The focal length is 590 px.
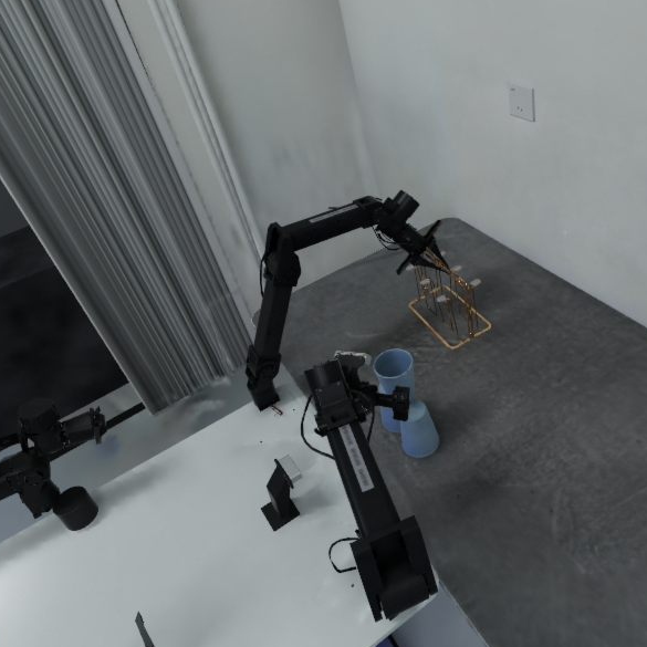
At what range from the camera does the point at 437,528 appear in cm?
118.0

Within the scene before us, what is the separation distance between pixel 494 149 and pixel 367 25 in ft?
2.27

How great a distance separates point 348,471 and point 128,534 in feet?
2.36

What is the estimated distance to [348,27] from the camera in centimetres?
203.2

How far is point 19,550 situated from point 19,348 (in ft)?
4.73

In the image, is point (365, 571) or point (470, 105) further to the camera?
point (470, 105)

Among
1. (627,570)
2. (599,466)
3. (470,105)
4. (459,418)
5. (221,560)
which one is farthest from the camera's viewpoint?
(470,105)

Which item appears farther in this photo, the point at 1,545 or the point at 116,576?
the point at 1,545

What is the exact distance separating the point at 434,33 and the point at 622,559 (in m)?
1.39

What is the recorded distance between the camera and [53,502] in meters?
1.40

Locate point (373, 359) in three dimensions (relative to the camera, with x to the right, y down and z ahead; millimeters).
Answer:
(140, 91, 1574)

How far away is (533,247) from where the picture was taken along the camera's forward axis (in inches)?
65.35

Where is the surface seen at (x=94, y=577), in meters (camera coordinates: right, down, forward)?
(-0.433, 0.489, 1.313)

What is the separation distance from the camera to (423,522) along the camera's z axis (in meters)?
1.20

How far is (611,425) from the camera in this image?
122.4 centimetres

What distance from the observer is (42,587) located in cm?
133.0

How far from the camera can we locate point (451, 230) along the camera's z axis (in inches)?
76.06

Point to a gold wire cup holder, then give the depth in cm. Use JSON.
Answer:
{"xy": [442, 299], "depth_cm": 141.5}
